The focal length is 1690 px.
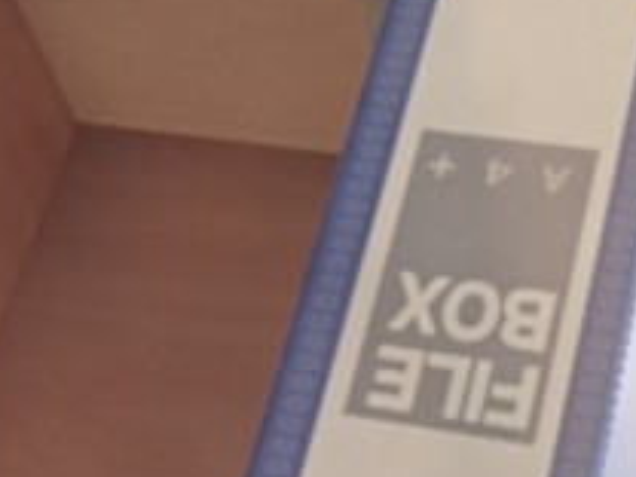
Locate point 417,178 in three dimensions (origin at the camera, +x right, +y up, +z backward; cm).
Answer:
(1.2, 0.7, -19.6)

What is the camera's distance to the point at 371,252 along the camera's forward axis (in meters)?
0.192

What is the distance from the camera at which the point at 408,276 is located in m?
0.189

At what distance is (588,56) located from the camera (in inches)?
7.91

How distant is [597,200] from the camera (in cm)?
19.0

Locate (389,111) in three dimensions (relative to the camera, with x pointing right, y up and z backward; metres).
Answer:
(0.009, 0.015, -0.202)

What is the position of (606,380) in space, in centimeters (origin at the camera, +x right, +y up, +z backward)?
(3.1, -1.5, -17.8)

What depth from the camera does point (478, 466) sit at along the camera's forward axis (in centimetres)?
17.6

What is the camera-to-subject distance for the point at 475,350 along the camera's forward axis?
18.3 cm

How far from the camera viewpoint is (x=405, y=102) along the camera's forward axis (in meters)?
0.202

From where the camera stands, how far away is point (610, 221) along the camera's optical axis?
0.188 meters

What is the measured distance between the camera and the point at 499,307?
0.185m
